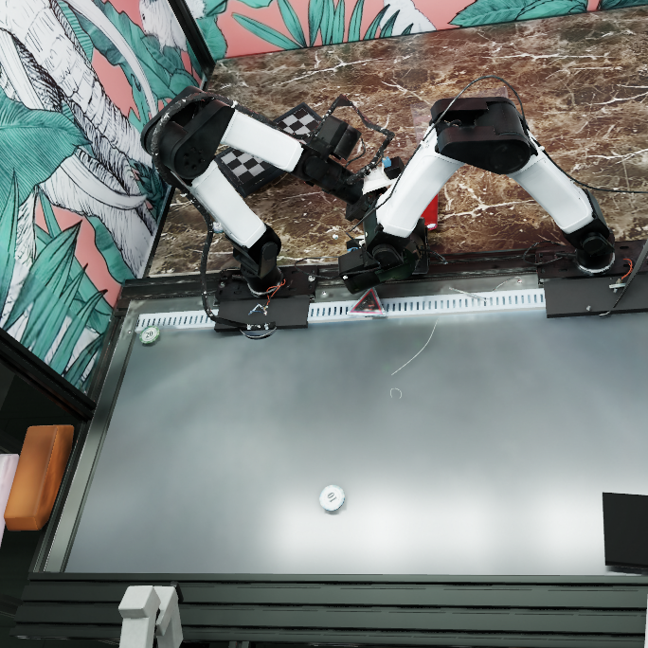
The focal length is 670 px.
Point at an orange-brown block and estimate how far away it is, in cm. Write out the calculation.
Position in the image: (36, 466)
Endpoints: (16, 471), (60, 483)
Span in the image = √((60 - 16)² + (483 - 471)²) = 46 px
Actual span ≈ 7.2 cm
Depth = focal length · actual span / span in the image = 670 · 7.2 / 46 = 104.9 cm
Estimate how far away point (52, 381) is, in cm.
111.8
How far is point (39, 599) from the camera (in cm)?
103.5
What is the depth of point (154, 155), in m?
0.970
